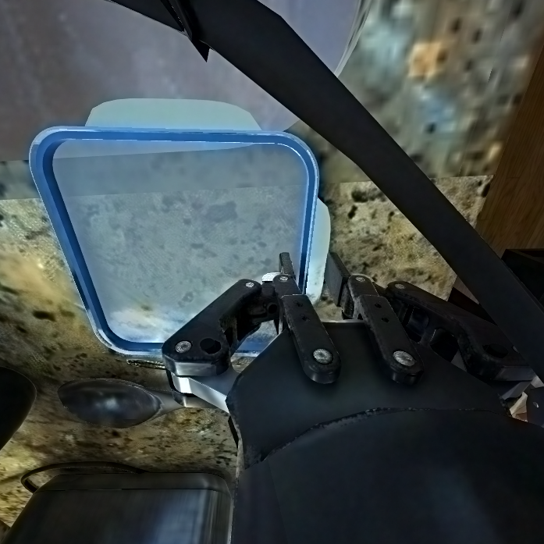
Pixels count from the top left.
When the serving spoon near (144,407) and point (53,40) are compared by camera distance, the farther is point (53,40).
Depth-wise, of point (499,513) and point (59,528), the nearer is point (499,513).
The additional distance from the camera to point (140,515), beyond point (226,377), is 18.5 cm.
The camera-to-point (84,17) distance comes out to 28.0 cm.
